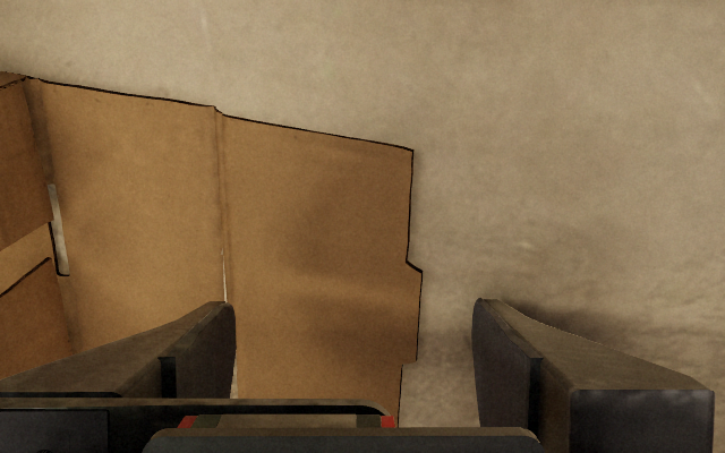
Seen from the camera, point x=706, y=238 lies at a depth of 17.5 cm.
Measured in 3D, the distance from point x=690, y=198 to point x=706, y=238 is 0.9 cm.
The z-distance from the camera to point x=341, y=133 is 19.7 cm.
